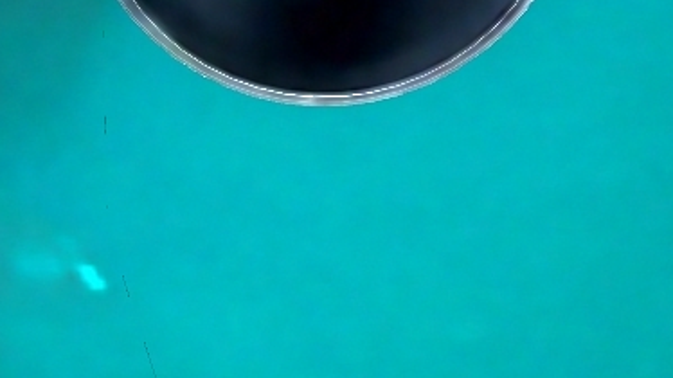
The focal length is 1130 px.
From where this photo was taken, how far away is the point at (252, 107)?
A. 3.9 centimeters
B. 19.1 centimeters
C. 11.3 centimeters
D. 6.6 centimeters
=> B.
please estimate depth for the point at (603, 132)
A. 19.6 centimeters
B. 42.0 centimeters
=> A.
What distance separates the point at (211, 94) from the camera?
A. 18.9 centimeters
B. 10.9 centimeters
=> A.
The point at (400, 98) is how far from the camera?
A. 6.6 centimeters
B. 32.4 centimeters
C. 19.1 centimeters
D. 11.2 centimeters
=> C.
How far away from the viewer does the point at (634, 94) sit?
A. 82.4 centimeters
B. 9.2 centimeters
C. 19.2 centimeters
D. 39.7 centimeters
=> C.
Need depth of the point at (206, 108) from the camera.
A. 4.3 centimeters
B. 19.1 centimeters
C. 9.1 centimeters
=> B.
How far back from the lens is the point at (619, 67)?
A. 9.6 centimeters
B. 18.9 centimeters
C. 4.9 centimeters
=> B.
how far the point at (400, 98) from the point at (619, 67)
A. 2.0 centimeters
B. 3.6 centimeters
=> B.
